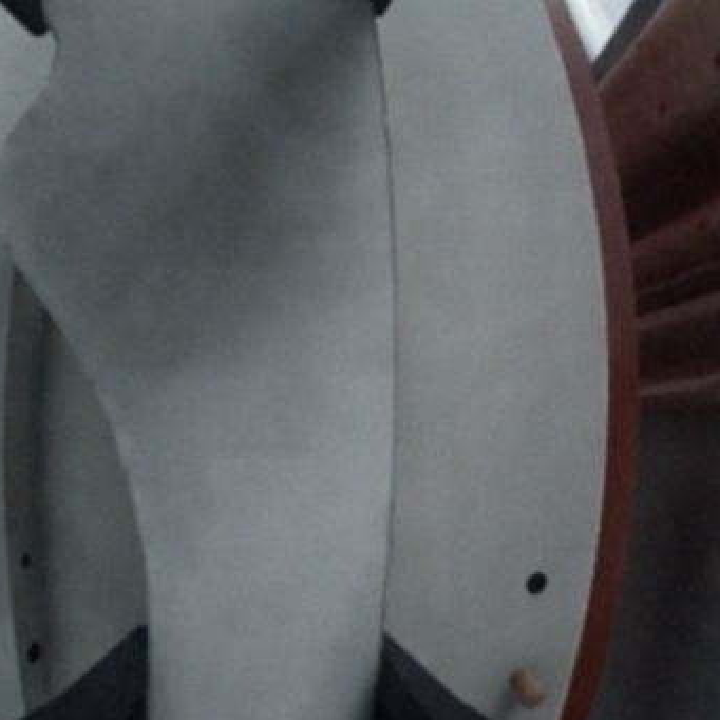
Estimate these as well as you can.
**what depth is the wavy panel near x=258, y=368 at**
The distance from the camera to the wavy panel near x=258, y=368 is 85mm.

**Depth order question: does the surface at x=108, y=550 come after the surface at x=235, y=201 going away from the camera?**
yes

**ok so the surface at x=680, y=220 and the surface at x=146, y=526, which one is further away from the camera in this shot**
Of the surface at x=680, y=220 and the surface at x=146, y=526, the one with the larger depth is the surface at x=680, y=220.

